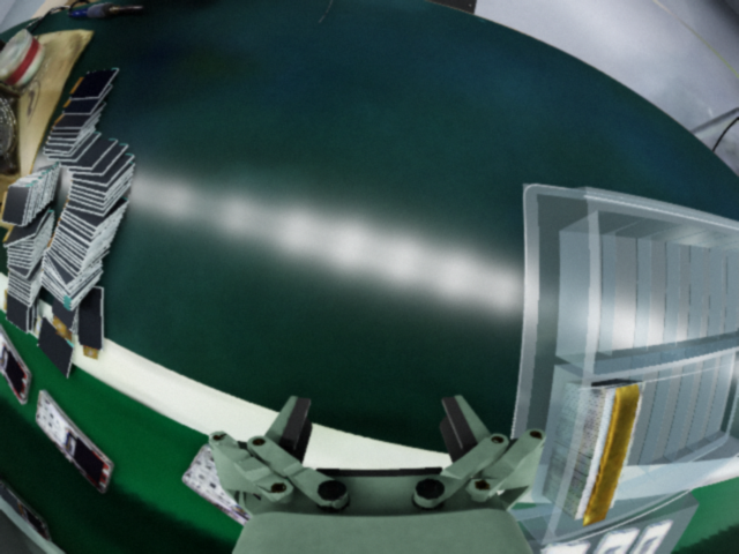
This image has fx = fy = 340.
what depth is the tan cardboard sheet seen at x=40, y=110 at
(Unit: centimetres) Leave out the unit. 24.3
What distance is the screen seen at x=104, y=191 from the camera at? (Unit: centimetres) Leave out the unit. 22.1
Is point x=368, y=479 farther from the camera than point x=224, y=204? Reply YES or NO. NO
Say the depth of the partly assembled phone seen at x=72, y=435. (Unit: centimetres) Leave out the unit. 24.2
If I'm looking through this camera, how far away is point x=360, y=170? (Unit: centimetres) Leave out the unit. 24.9
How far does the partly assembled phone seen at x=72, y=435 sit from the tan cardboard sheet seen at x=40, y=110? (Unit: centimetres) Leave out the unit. 40.5
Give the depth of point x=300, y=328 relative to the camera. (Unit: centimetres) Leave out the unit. 24.8
